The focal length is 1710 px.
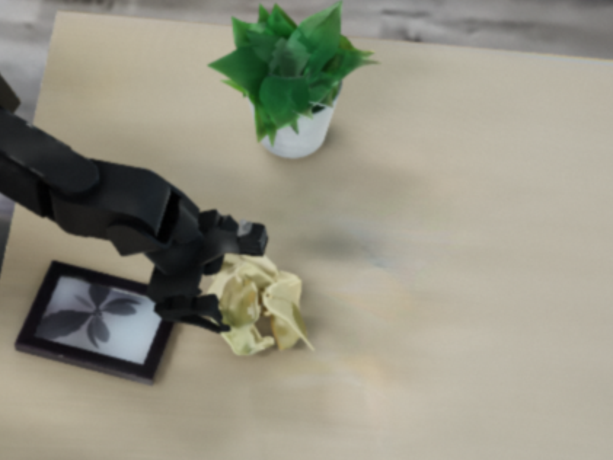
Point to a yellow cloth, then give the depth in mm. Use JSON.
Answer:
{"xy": [236, 277], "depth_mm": 1779}

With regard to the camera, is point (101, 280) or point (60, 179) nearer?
point (60, 179)

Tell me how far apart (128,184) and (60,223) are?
0.284 ft

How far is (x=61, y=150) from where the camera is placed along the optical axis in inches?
68.01

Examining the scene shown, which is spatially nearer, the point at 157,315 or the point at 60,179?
the point at 60,179

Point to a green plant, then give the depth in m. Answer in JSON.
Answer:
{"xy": [273, 61], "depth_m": 1.919}

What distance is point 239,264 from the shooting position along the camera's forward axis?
5.947 feet

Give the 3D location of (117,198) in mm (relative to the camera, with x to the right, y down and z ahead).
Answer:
(-186, -31, 1710)

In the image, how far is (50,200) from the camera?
1.76m

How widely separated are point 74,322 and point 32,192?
0.19 metres

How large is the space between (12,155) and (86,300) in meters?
0.22

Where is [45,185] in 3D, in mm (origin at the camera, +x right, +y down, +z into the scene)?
(-259, -44, 1736)

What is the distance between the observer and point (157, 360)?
182.9 centimetres

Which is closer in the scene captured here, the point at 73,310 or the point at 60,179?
the point at 60,179

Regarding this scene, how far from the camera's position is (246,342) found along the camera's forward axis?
1.82 meters

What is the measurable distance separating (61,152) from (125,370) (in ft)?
0.82

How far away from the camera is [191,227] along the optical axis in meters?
1.75

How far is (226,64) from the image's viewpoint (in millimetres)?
1894

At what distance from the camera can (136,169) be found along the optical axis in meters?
1.73
